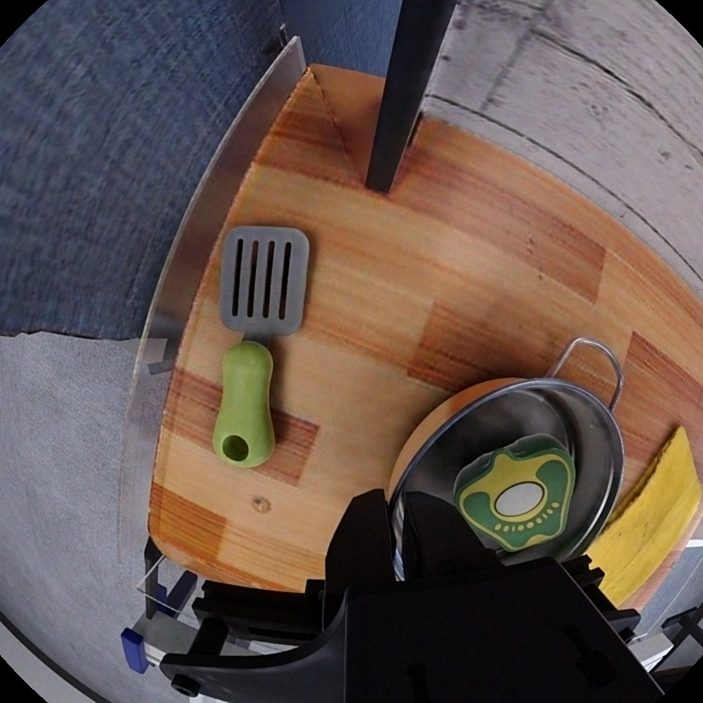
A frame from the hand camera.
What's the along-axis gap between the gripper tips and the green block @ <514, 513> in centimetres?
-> 0.6 cm
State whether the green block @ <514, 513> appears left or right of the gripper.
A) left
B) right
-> B) right
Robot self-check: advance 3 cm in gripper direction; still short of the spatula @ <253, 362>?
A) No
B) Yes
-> A) No
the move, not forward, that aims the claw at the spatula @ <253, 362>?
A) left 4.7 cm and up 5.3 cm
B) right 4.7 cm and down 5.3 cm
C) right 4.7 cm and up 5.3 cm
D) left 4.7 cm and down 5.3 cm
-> A) left 4.7 cm and up 5.3 cm
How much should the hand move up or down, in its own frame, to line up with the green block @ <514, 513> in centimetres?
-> down 0.6 cm
